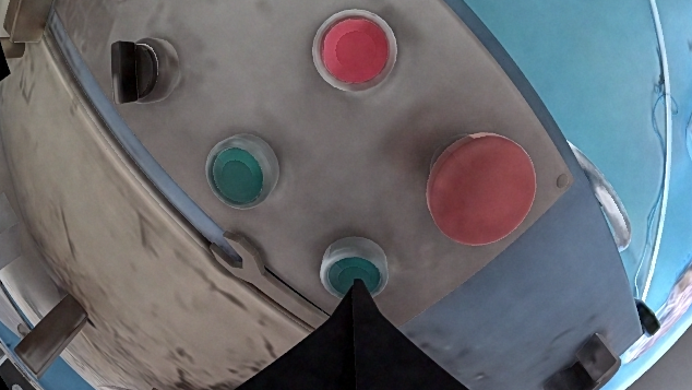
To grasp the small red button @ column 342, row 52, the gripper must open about 1 inch.
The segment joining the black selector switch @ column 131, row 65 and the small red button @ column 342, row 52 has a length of 3 inches.
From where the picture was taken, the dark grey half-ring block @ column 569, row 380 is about 6 inches away.
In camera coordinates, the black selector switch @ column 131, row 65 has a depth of 3 inches.
